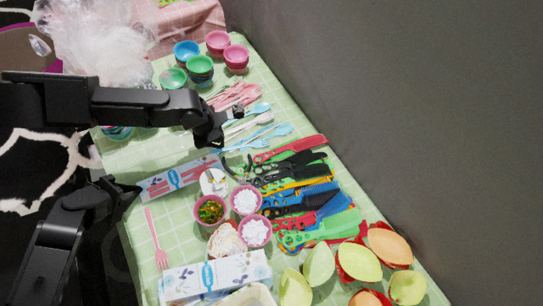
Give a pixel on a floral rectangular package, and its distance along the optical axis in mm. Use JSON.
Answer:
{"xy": [179, 288], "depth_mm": 701}

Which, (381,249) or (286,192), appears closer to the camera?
(381,249)

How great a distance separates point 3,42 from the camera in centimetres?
144.5

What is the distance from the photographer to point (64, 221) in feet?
2.149

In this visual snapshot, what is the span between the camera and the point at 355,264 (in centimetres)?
75.6

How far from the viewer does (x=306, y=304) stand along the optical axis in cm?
71.3

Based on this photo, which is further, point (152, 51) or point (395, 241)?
point (152, 51)

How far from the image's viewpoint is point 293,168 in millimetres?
898

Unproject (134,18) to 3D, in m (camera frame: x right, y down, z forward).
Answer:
(-0.486, -0.477, 1.224)

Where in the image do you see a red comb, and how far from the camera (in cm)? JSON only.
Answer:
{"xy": [280, 221], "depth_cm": 82.1}

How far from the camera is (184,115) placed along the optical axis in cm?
73.0

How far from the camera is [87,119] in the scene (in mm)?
689

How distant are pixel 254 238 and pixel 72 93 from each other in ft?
1.550

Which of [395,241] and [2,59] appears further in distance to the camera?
[2,59]

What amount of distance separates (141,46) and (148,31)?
0.045m

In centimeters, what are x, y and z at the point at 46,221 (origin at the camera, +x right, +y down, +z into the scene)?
(-41.6, 12.6, 63.9)

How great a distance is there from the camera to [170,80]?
100.2 centimetres

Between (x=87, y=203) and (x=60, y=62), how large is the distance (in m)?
1.066

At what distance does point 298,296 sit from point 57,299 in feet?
1.486

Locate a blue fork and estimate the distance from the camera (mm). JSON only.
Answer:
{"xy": [254, 144], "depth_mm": 941}
